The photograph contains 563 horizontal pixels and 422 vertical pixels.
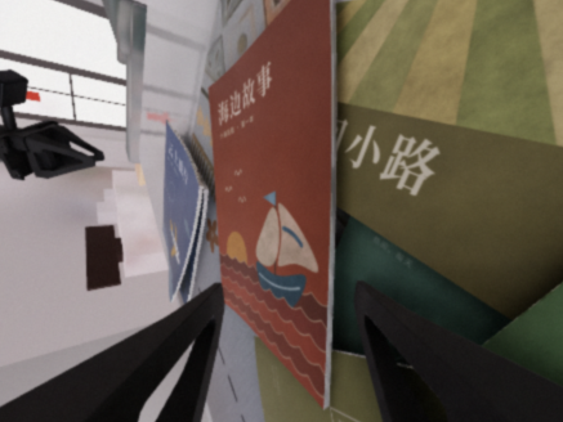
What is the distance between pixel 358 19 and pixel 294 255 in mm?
124

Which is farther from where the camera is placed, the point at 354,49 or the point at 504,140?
the point at 354,49

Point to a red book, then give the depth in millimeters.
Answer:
[280, 91], 160 millimeters

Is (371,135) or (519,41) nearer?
(519,41)

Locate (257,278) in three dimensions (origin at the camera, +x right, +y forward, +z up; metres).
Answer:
(-0.020, 0.194, -0.055)

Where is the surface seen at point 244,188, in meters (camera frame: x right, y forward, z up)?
(-0.032, 0.210, 0.019)

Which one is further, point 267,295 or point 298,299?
point 267,295

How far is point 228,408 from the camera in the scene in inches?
11.00

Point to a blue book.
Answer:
(182,170)

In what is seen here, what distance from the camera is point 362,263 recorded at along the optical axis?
12.0 centimetres

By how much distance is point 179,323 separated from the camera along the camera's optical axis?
0.070 meters

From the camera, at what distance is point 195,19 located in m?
0.312

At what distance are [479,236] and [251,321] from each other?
178 mm

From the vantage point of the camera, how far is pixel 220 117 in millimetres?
239

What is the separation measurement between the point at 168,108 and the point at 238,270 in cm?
36.0

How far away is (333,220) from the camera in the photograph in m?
0.123

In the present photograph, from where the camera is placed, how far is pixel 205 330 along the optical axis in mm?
97

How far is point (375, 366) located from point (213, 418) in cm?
35.2

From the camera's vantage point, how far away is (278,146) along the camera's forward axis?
16.3 centimetres
